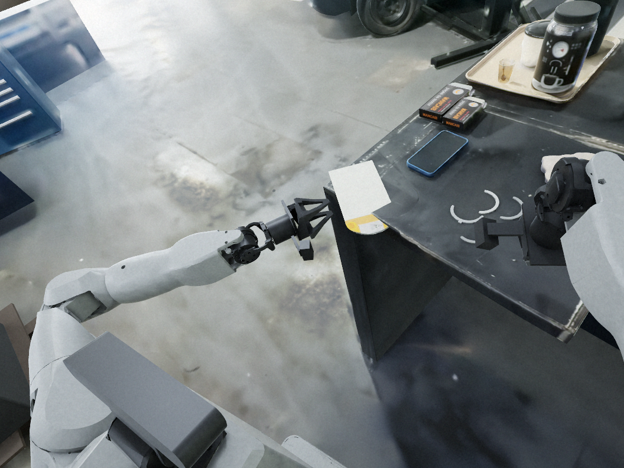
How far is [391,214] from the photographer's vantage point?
2.613ft

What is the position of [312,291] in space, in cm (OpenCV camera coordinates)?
(1.0, 33.0, 201.4)

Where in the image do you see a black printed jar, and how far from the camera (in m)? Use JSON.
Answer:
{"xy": [568, 49], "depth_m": 0.829}

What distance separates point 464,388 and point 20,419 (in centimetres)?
211.0

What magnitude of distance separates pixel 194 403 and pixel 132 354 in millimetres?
90

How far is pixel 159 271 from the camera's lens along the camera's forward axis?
79.7 cm

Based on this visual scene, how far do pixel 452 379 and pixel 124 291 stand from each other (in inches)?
55.07

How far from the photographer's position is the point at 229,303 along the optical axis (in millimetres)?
2084

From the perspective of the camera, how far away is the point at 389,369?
163.9 cm

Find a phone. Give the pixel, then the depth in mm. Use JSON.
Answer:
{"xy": [438, 156], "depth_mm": 865}

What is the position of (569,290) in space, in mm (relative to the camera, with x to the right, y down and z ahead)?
(454, 100, 594)

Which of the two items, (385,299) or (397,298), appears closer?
(385,299)

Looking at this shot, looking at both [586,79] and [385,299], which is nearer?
[586,79]

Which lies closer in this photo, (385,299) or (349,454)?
(385,299)

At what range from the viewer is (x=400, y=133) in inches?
38.10

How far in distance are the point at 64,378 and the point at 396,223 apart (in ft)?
2.194

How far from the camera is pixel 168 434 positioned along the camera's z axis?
0.908 ft

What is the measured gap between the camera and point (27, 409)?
174.2 centimetres

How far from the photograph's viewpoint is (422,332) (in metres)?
1.718
